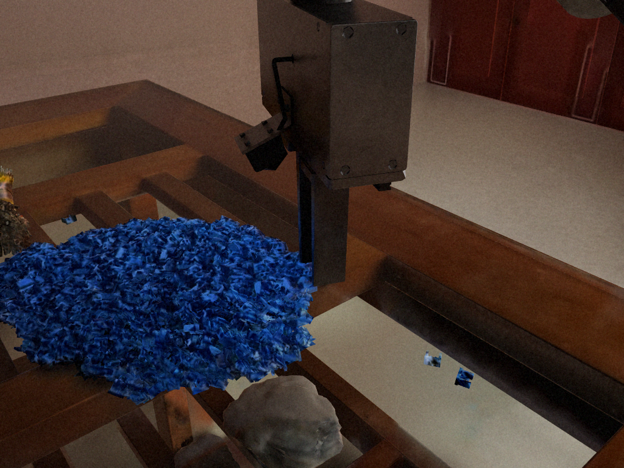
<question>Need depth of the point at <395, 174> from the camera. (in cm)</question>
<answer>Maybe 31.4 centimeters.</answer>
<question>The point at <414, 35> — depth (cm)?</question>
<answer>Looks like 28.1 centimeters.</answer>
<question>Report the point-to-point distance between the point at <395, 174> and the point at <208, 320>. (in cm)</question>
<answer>Somewhere around 14.0 centimeters.</answer>
